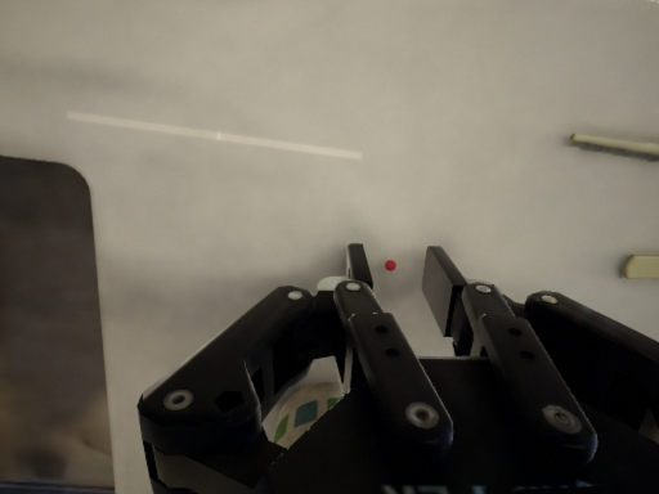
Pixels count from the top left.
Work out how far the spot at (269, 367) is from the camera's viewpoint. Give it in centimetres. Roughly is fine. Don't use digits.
Ten centimetres
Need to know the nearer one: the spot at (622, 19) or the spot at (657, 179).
The spot at (622, 19)
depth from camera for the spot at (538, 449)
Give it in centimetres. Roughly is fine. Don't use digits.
Seven centimetres
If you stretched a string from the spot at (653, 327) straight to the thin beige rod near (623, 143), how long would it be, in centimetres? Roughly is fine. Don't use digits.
Ten centimetres
